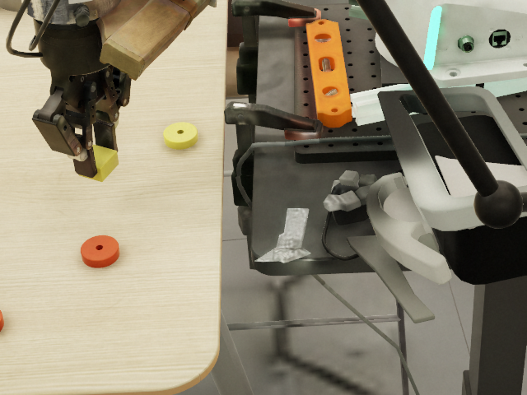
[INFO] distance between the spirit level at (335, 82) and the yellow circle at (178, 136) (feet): 0.6
